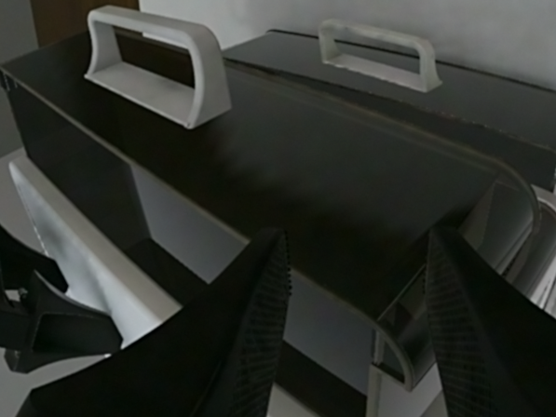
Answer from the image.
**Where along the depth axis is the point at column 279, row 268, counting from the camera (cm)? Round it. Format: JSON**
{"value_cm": 10}

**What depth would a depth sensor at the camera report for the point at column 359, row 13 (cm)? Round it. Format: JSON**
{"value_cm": 40}

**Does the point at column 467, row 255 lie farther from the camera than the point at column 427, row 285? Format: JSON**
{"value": false}

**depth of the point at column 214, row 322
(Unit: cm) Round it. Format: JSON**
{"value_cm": 7}

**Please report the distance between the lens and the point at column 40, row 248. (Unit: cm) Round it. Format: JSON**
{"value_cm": 90}

